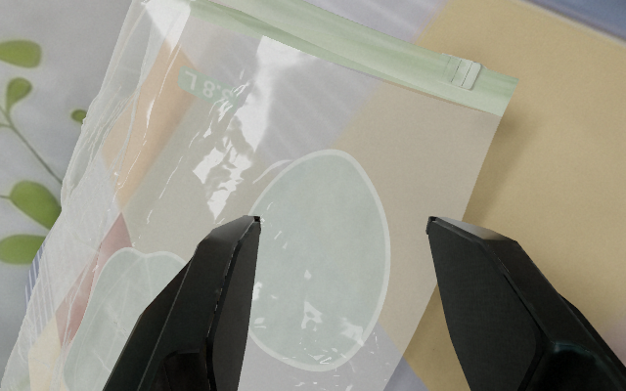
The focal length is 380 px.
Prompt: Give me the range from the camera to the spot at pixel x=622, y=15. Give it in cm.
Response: About 14 cm.

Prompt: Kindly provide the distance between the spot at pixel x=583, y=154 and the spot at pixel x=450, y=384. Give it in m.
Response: About 0.10 m.

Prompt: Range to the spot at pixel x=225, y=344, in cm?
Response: About 6 cm.

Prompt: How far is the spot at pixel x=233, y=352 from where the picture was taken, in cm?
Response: About 7 cm.

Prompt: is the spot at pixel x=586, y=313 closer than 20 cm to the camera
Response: Yep.

